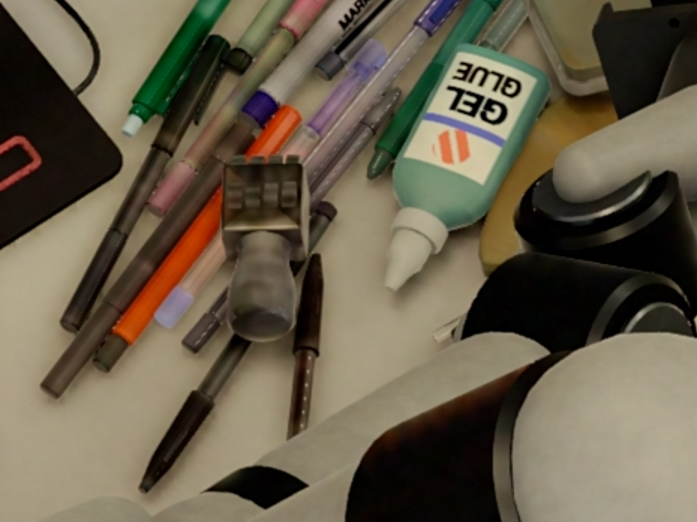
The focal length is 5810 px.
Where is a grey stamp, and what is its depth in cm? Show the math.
Pixel: (267, 300)
Edge pixels: (223, 248), (307, 248)
Span in pixels = 307 - 223 = 84 px
Real span ≈ 3.2 cm
Depth = focal length · real span / span in pixels = 5810 · 3.2 / 84 = 221.3 cm
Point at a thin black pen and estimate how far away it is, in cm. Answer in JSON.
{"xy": [159, 156], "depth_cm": 227.7}
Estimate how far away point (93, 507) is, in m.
1.744
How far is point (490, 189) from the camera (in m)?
2.252
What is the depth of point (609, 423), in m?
1.475
